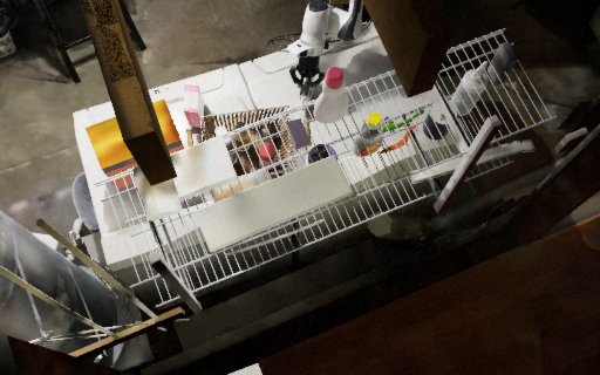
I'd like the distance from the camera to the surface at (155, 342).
10.8 ft
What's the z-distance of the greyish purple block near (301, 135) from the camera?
6.1 ft
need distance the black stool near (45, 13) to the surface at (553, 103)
8.5 ft
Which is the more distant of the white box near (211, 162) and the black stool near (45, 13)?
the black stool
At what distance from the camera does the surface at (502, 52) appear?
6.4 ft
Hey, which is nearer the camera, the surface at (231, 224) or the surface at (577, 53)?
the surface at (231, 224)
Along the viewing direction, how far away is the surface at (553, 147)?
11.9 ft
